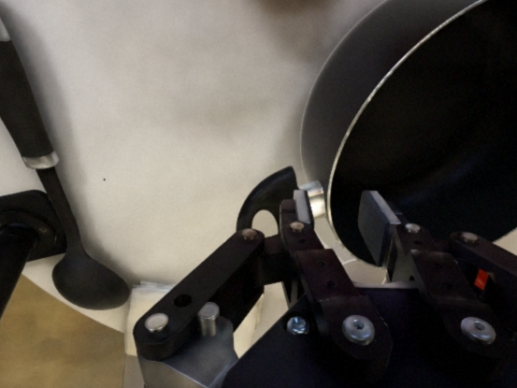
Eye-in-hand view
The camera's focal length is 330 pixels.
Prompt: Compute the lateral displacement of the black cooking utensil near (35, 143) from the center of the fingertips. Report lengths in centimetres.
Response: Left 21.2 cm

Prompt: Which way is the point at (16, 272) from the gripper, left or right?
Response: Left

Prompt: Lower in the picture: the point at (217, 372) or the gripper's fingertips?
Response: The point at (217, 372)

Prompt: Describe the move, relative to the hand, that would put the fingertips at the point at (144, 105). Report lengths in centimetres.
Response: Left 13.8 cm, up 3.1 cm, forward 12.8 cm

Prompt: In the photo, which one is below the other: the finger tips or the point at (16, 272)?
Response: The point at (16, 272)

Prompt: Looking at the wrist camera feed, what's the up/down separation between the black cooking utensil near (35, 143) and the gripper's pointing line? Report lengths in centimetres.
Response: Up 0.8 cm

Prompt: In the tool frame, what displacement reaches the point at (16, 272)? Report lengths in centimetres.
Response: Left 24.3 cm, down 9.5 cm, forward 6.6 cm

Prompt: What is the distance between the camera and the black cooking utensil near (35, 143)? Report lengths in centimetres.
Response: 25.3 cm

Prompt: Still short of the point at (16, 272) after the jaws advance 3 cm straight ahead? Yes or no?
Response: Yes

